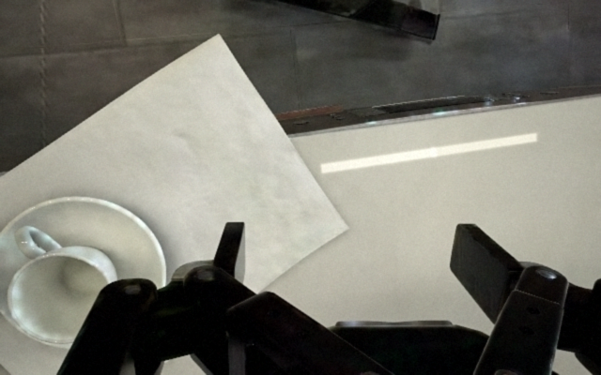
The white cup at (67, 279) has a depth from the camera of 0.293m.
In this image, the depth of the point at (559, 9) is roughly 1.269m.
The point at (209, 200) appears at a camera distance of 0.311m.
